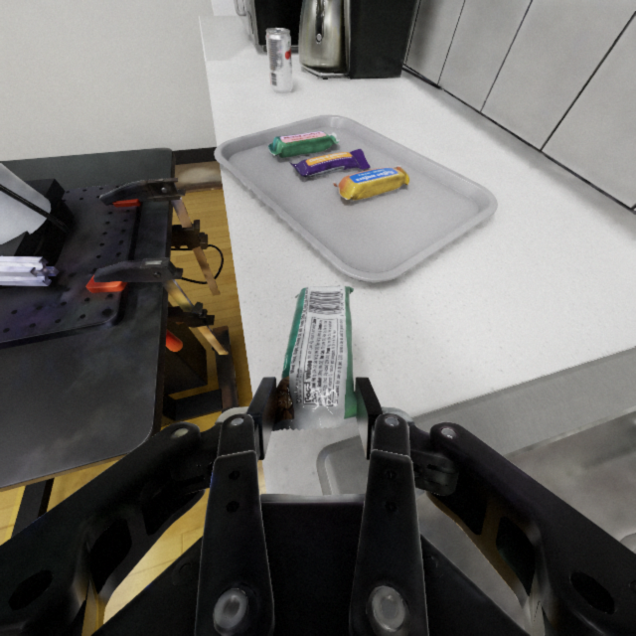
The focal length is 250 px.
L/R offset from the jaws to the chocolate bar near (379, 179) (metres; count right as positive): 0.094
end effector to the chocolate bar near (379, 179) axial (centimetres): 29.0
